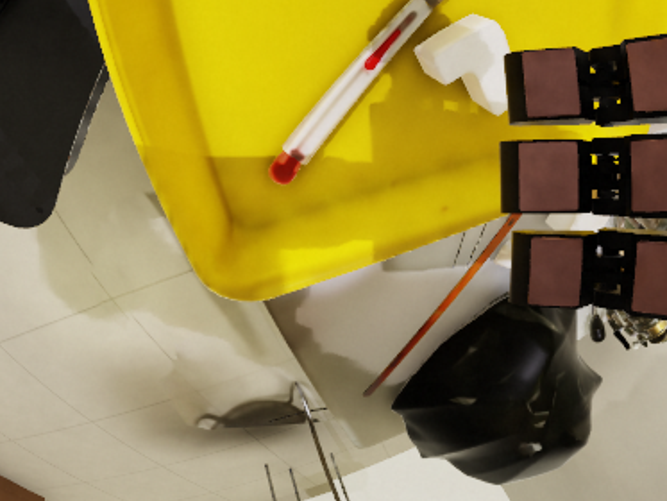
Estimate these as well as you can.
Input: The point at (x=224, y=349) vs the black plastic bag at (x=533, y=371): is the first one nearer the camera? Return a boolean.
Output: false
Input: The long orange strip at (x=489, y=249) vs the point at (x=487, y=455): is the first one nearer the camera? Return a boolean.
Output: true
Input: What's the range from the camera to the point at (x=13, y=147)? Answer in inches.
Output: 17.9 in
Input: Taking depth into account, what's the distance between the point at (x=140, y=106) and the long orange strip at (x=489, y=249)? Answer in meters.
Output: 0.314 m
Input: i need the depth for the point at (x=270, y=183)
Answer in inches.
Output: 10.0 in
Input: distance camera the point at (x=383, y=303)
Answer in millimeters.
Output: 367 mm
